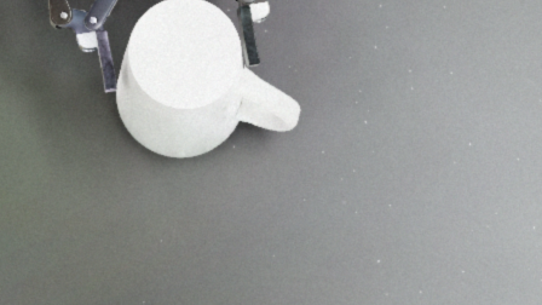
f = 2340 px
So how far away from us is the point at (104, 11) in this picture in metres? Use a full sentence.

Looking through the camera, the point at (104, 11) is about 1.46 m away.

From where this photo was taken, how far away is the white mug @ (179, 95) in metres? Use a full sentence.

The white mug @ (179, 95) appears at a camera distance of 1.43 m.

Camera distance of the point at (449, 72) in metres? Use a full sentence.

The point at (449, 72) sits 1.58 m from the camera.

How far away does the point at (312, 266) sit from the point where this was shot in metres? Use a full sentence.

The range from the camera to the point at (312, 266) is 1.54 m.

